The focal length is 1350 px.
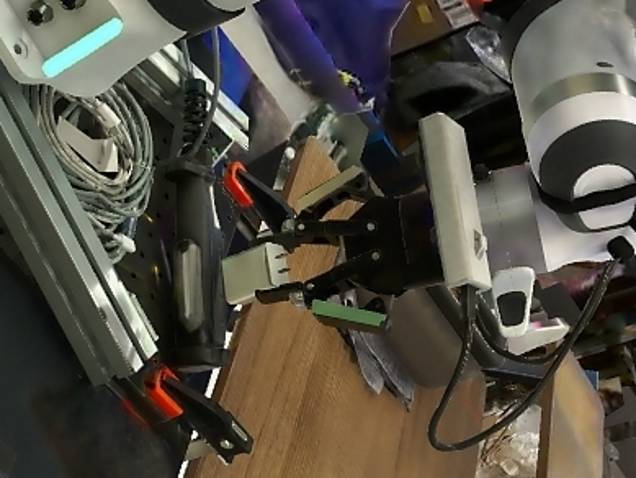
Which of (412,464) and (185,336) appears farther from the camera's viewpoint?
(412,464)

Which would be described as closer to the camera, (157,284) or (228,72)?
(157,284)

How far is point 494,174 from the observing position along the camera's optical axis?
104.0cm

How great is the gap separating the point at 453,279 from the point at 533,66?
170mm

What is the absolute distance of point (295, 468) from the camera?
1333 millimetres

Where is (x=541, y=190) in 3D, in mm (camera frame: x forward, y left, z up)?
(968, -162, 35)

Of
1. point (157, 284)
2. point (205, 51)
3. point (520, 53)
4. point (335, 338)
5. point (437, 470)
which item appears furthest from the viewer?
point (437, 470)

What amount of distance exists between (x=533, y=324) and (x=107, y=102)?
0.65m

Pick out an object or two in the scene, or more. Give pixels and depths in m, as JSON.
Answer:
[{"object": "white charger", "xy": [247, 269], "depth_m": 1.080}]

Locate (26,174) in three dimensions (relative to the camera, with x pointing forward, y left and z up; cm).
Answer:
(98.2, 20.9, 4.7)

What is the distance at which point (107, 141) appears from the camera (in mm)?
1121

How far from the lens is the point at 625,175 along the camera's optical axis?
936mm

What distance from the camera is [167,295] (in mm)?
1149

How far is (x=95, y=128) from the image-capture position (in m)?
1.14

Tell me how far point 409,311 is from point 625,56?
0.56 m

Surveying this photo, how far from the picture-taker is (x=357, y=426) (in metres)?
1.46

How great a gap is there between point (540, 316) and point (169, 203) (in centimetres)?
58.9

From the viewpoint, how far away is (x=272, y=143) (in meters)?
1.40
